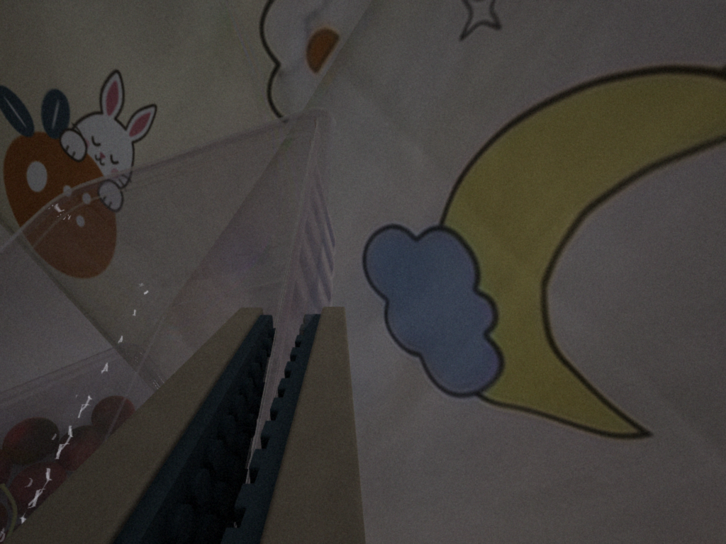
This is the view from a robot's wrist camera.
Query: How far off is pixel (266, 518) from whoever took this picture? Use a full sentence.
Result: Pixel (266, 518) sits 1.2 in from the camera.
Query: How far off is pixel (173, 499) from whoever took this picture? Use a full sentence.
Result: Pixel (173, 499) sits 1.3 in from the camera.
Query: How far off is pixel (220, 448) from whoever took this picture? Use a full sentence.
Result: Pixel (220, 448) sits 1.7 in from the camera.
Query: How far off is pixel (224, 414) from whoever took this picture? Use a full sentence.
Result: Pixel (224, 414) sits 1.8 in from the camera.
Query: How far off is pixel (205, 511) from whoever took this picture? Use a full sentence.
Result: Pixel (205, 511) sits 1.6 in from the camera.
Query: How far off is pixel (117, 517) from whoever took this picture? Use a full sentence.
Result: Pixel (117, 517) sits 1.2 in from the camera.
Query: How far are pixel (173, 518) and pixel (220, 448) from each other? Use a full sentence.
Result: A string stretched from pixel (173, 518) to pixel (220, 448) would measure 0.4 in.
